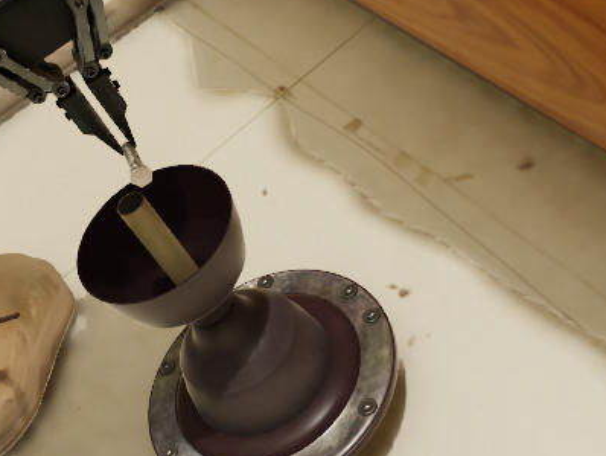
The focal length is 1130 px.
### Tell me the distance between the hourglass-shaped pedestal at (x=329, y=415) and the surface at (x=267, y=115). Round it.
I get 0.40 m.

### What is the depth value of the hourglass-shaped pedestal at (x=329, y=415)? Round it.
That's 0.77 m.

### Please tell me the depth of the surface at (x=290, y=29) as seen from the camera. Round it.
Roughly 1.16 m from the viewpoint.

### What's the depth to the surface at (x=597, y=232)? Round it.
Estimated at 0.85 m.

